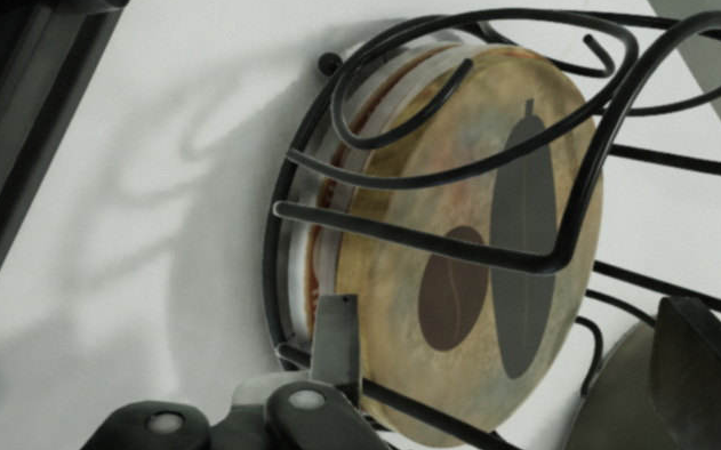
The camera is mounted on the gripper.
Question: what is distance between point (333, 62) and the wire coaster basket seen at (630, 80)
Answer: about 7 centimetres

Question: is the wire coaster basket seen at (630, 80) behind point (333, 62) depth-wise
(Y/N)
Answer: N

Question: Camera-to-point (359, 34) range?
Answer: about 22 centimetres

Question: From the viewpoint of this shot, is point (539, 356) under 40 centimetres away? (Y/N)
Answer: Y

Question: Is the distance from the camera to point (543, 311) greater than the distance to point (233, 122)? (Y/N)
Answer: Y

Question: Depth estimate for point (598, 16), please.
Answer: about 19 centimetres

